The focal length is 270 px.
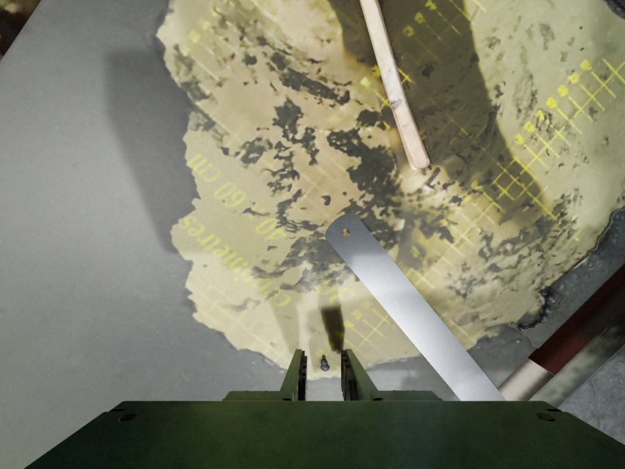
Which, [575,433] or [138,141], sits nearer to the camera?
[575,433]

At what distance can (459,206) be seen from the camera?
0.183m

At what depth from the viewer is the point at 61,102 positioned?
17.2 centimetres

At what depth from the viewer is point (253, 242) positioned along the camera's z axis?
0.185 meters

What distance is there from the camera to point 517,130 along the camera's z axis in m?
0.177

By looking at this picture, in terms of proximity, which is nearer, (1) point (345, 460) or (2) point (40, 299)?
(1) point (345, 460)

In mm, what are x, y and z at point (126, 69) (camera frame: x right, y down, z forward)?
(-118, -105, 170)

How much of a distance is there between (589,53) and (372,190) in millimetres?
162

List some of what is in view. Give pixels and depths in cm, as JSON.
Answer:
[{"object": "steel ruler", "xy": [392, 288], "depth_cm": 18.8}, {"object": "wooden stick", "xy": [413, 138], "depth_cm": 17.0}, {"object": "dark grey lumpy strip", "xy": [555, 299], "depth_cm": 18.6}]

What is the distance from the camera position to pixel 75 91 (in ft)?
0.563

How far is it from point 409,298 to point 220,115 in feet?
0.582

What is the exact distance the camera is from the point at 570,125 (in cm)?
17.7

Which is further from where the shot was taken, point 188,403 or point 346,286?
point 346,286

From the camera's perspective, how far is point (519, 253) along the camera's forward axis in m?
0.188

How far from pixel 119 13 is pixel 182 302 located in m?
0.188

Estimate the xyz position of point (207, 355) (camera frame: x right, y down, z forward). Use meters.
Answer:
(-0.077, 0.088, 0.195)

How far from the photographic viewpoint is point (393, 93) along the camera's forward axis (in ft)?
0.556

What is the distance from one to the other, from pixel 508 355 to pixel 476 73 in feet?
0.648
